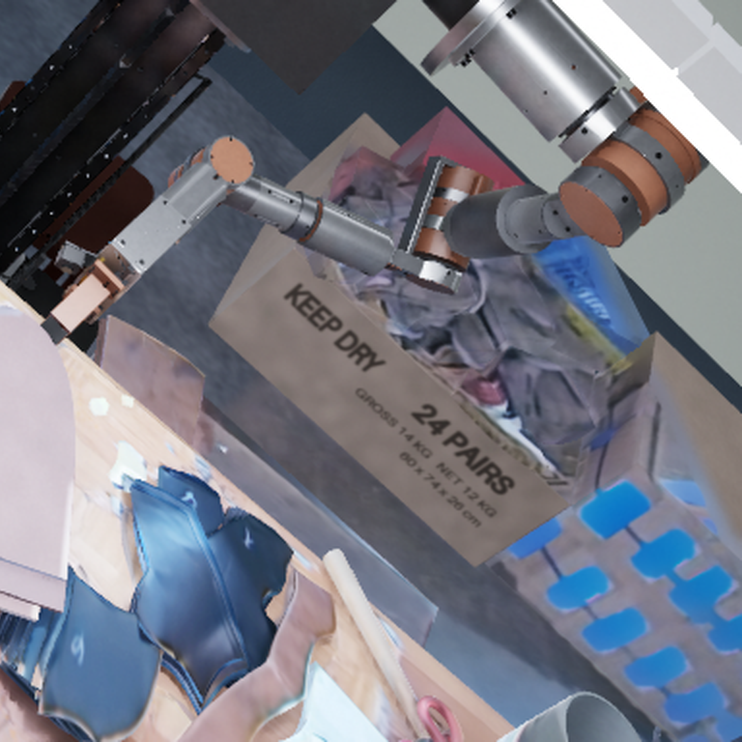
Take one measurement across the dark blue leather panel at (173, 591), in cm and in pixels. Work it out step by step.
Physical size ≈ 20.8 cm
Edge pixels: (132, 487), (210, 683)
Size in pixels = √((210 − 132)² + (683 − 487)²) = 211 px
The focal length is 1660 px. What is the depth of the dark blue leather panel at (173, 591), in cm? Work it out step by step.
Distance from the camera = focal length × physical size ÷ size in pixels = 1660 × 20.8 ÷ 211 = 163.6 cm
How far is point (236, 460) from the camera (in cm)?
230.4
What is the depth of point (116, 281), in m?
1.630
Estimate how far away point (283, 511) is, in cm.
231.1
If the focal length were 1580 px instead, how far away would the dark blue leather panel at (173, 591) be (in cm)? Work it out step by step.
Distance from the camera = focal length × physical size ÷ size in pixels = 1580 × 20.8 ÷ 211 = 155.8 cm
